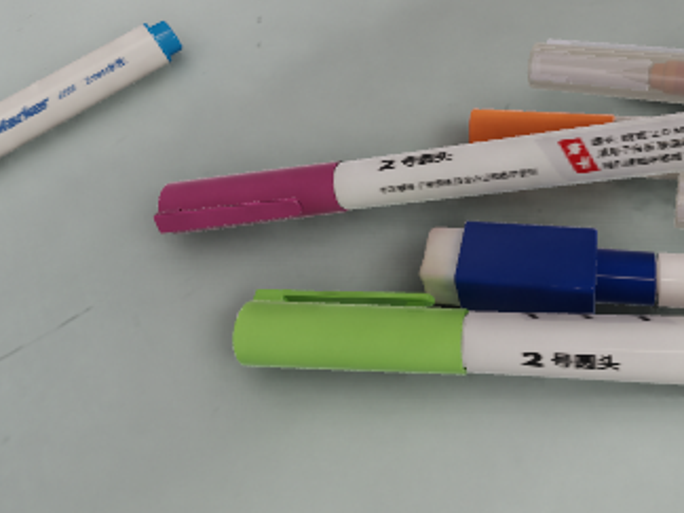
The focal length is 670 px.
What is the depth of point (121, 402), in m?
0.123
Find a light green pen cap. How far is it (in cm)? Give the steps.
Pixel: (319, 324)
Opposite edges: (234, 326), (461, 334)
Span in pixels = sqrt((461 - 234)**2 + (334 - 326)**2) = 227 px
Physical span ~ 4.0 cm
Distance = focal length * physical span / span in pixels = 670 * 4.0 / 227 = 11.8 cm
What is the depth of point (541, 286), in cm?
11.0
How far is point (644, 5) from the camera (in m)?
0.180
